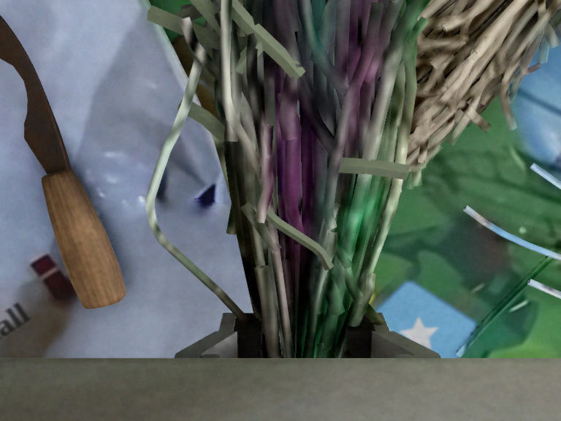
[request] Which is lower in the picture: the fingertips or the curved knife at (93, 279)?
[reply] the fingertips
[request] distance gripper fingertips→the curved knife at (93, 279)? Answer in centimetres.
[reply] 13.8
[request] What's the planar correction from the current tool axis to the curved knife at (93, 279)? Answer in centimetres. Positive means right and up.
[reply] [-11.0, -1.4]
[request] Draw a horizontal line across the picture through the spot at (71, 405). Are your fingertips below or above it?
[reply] above
